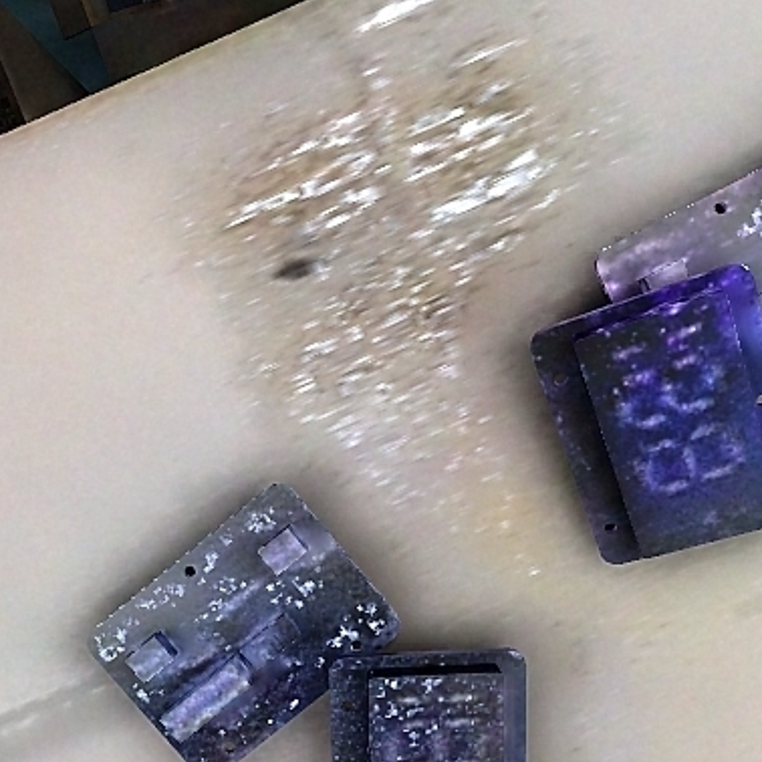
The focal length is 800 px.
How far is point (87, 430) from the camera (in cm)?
13.6
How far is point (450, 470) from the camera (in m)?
0.137
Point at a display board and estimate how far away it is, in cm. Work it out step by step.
Position in the image: (204, 644)
Edge pixels: (145, 714), (344, 551)
Apparent size = √((344 - 145)² + (714 - 551)²) = 257 px
True size ≈ 4.4 cm
Depth = focal length × true size / apparent size = 800 × 4.4 / 257 = 13.7 cm
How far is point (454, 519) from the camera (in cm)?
13.8
